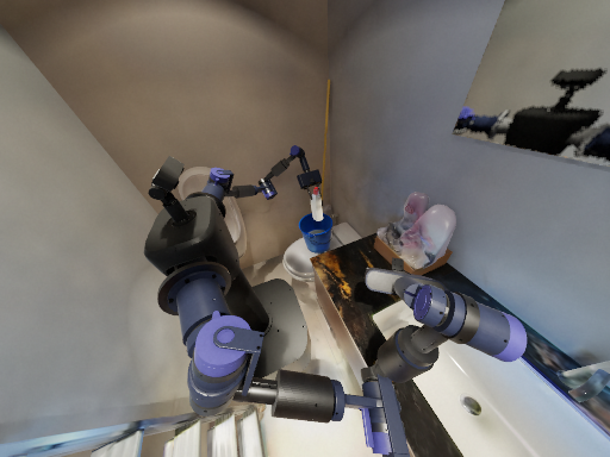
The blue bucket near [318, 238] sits 1.31 metres from the camera.
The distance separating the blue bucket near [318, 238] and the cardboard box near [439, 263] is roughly 0.72 metres.
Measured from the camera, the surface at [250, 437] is 0.92 metres away.
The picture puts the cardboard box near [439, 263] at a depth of 0.80 metres.
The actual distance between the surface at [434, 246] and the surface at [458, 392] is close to 0.51 metres.
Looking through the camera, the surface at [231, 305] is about 0.82 metres away.
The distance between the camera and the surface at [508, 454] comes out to 0.51 metres.
